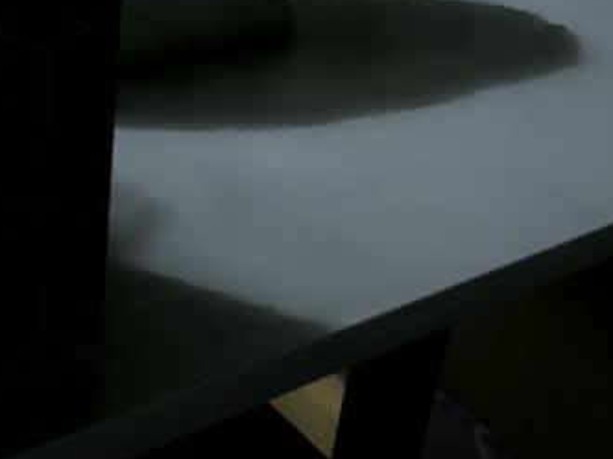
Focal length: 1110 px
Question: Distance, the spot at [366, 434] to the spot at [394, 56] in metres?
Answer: It comes to 0.633 meters.

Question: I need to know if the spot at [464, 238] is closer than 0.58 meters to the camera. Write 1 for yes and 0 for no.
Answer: 1

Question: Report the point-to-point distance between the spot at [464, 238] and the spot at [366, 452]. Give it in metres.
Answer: About 0.749 meters, straight-line.

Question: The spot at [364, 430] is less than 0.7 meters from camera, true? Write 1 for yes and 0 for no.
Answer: 0

